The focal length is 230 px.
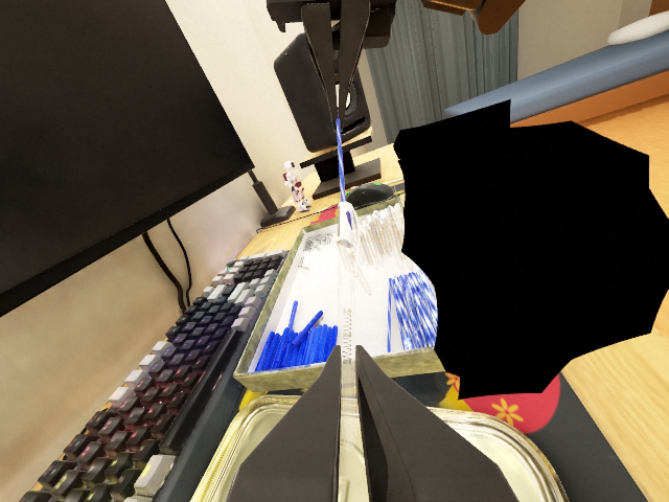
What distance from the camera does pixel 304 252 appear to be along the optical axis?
1.456 ft

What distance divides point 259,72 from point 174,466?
1275mm

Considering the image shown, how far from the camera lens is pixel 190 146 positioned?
385 mm

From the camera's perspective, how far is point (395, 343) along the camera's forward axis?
8.51 inches

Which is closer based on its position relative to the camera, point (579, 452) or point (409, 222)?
point (409, 222)

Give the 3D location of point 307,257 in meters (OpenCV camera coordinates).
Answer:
(-0.049, 0.013, 0.422)

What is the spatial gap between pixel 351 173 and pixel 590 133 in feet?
2.667

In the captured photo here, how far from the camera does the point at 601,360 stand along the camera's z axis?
0.155 meters

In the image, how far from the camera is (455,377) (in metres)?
0.177

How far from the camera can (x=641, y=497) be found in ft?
0.353

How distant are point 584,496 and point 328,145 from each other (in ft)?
2.293

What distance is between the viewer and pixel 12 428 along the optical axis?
26.0 centimetres

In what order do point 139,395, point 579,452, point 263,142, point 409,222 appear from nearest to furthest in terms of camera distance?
1. point 409,222
2. point 579,452
3. point 139,395
4. point 263,142

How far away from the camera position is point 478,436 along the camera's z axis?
0.143 metres

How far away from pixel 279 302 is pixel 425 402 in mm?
211

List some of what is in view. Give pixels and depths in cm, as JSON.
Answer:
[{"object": "pen", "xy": [346, 248], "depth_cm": 13.8}, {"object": "black stand", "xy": [278, 214], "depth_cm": 67.5}]

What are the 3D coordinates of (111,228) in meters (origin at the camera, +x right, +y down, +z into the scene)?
(-0.253, -0.025, 0.259)

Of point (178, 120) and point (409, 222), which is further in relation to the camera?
point (178, 120)
